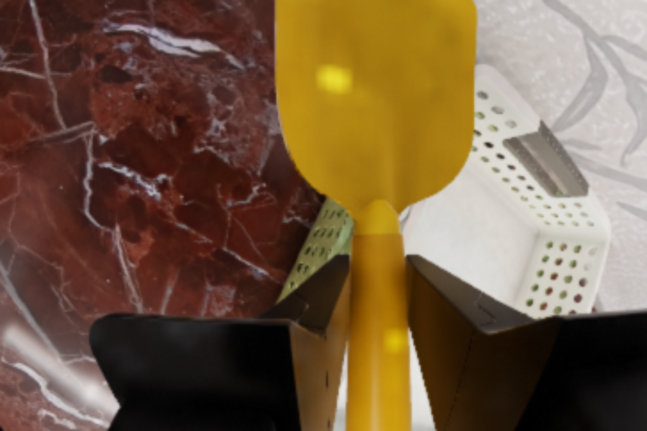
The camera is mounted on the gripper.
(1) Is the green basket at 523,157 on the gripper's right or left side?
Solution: right
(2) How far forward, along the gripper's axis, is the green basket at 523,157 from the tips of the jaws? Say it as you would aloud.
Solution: fourteen centimetres
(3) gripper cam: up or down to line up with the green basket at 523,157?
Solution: up
